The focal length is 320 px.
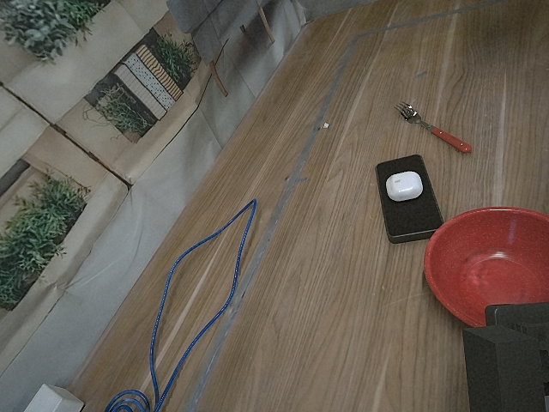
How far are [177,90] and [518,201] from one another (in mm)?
674

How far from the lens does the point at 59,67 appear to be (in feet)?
1.792

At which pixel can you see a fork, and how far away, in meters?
(413, 118), 0.632 meters

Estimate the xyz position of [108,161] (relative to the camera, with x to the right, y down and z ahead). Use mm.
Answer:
(-336, -89, 641)

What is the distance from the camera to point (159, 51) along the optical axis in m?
0.670

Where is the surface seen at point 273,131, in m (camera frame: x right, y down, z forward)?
(-0.003, -0.192, 0.821)

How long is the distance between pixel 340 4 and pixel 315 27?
12.0cm

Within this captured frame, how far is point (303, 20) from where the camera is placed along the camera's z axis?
1212mm

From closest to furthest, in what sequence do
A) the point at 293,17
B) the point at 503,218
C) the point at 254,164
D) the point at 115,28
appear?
the point at 503,218 → the point at 115,28 → the point at 254,164 → the point at 293,17

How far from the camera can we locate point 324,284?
48.6cm

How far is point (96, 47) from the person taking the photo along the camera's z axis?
0.576 meters

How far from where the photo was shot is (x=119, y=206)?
25.86 inches

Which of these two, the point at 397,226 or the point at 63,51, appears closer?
the point at 397,226

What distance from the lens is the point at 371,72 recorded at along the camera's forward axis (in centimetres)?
80.5

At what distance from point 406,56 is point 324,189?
0.445m

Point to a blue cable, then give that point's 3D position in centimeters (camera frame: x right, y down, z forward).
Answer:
[151,362], at (-19.9, 25.3, 51.3)

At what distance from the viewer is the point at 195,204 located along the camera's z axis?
0.760m

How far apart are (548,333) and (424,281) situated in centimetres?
22.6

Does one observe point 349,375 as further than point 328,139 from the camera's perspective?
No
